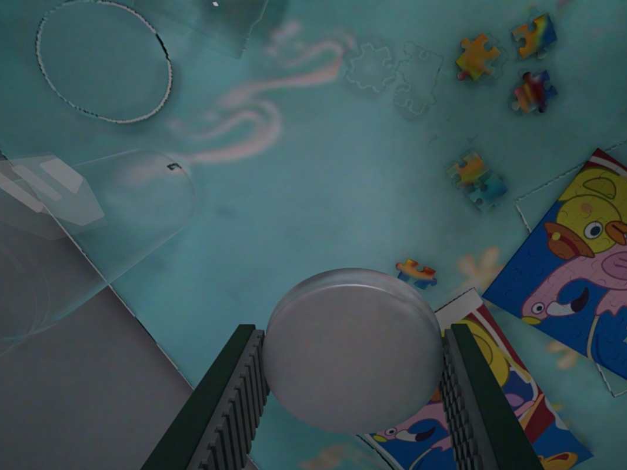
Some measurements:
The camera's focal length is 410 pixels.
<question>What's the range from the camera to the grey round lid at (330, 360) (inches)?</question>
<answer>4.6</answer>
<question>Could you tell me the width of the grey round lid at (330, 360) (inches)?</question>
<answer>2.0</answer>
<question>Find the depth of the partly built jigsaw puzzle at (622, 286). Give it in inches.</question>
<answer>9.4</answer>
